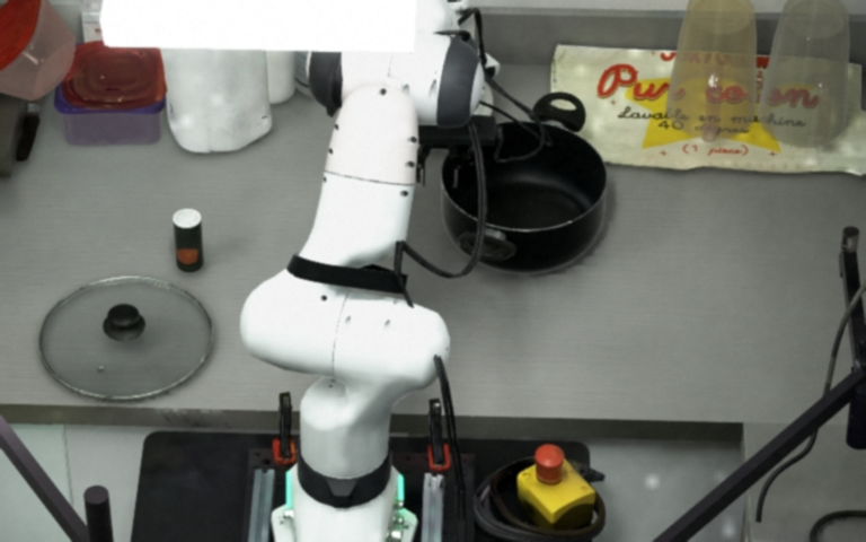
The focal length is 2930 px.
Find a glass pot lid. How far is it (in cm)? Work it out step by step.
Pixel: (116, 325)
Edge pixels: (38, 338), (213, 338)
Apparent span = 213 - 38 = 175 px
Physical span ≈ 24.4 cm
Distance = focal length · physical span / apparent span = 2930 · 24.4 / 175 = 408.5 cm
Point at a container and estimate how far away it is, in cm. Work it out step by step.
Pixel: (90, 124)
Edge pixels: (64, 130), (161, 126)
Apparent span = √((161 - 64)² + (130 - 126)²) = 97 px
Physical span ≈ 14.5 cm
Distance = focal length · physical span / apparent span = 2930 · 14.5 / 97 = 438.0 cm
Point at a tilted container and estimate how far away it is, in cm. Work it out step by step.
Pixel: (49, 62)
Edge pixels: (19, 96), (63, 20)
Apparent span = √((63 - 19)² + (96 - 20)²) = 88 px
Physical span ≈ 13.2 cm
Distance = focal length · physical span / apparent span = 2930 · 13.2 / 88 = 439.5 cm
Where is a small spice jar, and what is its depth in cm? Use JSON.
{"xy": [185, 263], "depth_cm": 420.6}
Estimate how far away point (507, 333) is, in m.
4.132
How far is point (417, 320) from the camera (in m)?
3.493
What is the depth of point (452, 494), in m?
3.844
